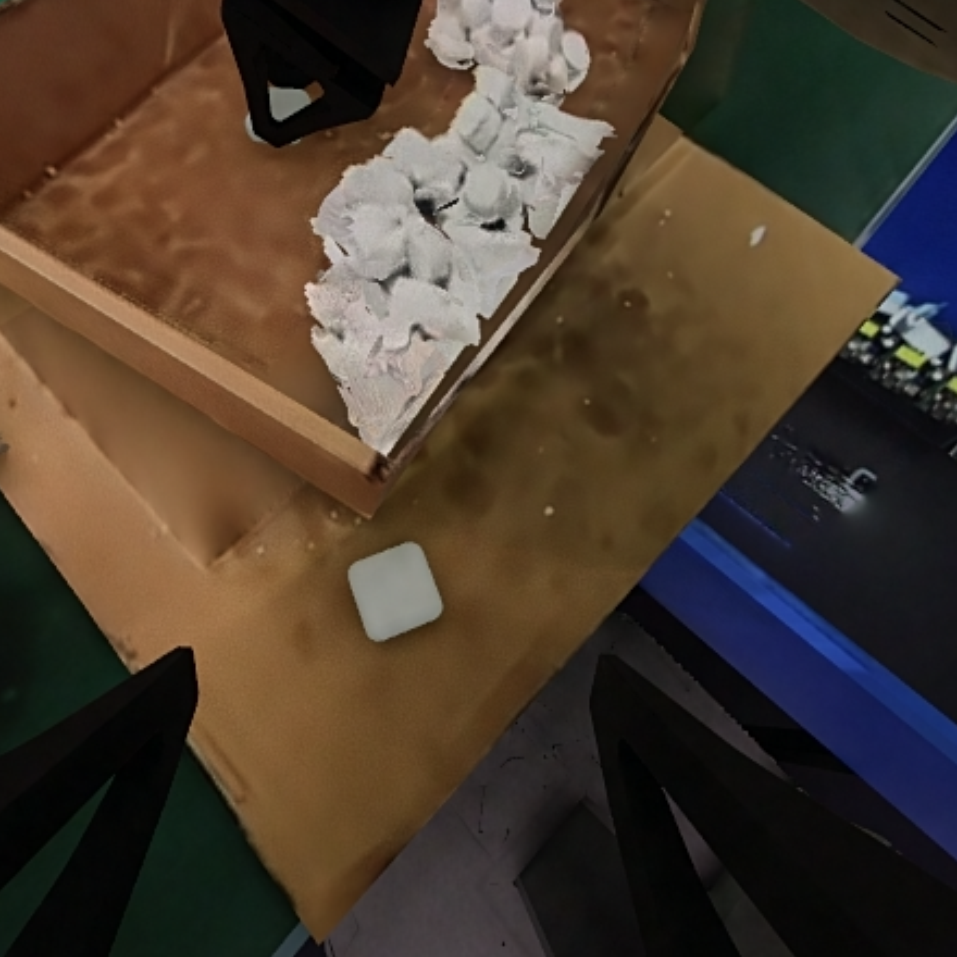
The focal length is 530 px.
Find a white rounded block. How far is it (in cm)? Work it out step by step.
Pixel: (403, 581)
Edge pixels: (380, 552), (408, 629)
Size in the image = √((408 − 380)² + (629 − 552)²) = 82 px
Physical size ≈ 2.9 cm
Distance = focal length × physical size / size in the image = 530 × 2.9 / 82 = 18.7 cm
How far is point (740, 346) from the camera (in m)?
0.25
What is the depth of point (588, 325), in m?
0.25
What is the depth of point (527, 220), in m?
0.27
